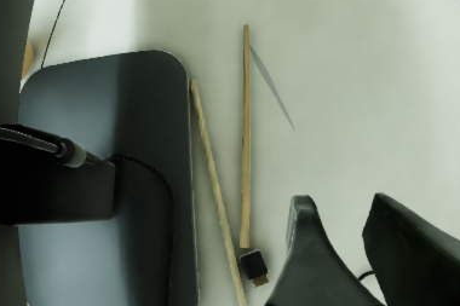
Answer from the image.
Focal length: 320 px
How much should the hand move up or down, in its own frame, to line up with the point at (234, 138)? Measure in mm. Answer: The gripper's vertical error to the point at (234, 138), expressed in its own frame, is 23 millimetres down.
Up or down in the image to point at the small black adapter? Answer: Direction: down.
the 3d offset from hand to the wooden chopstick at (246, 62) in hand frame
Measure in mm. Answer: 28 millimetres left, 33 millimetres up and 162 millimetres forward to get there.
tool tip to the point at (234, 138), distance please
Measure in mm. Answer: 140 millimetres in a straight line.
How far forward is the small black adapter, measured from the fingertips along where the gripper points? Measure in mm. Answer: 74 millimetres ahead.
